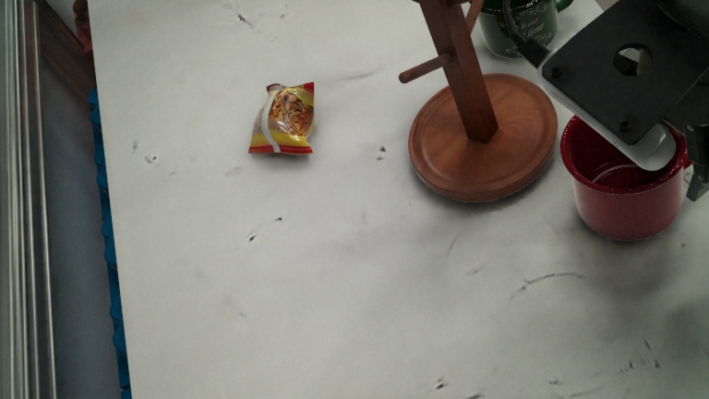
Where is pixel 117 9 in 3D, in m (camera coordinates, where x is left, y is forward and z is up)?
(0.341, 1.127, 0.273)

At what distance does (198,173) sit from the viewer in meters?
0.896

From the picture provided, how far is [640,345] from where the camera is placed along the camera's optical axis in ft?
2.067

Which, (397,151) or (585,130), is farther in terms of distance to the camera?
(397,151)

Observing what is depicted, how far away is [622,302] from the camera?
654mm

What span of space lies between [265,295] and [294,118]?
19.5 centimetres

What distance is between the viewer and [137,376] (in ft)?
2.531

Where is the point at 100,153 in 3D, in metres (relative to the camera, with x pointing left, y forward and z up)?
(0.421, 1.297, 0.076)

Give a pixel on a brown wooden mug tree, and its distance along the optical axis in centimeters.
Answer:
(469, 160), 76.2 centimeters

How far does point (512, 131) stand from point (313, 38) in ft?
1.020

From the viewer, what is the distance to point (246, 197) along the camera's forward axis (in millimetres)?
853

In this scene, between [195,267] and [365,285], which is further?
[195,267]

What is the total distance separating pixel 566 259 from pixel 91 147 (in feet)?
3.601

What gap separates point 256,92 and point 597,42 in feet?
1.898

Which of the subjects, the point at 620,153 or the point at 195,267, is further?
the point at 195,267

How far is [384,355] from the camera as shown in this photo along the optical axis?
2.290 feet

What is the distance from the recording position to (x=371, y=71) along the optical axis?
0.895 meters

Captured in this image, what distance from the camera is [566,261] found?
690 mm
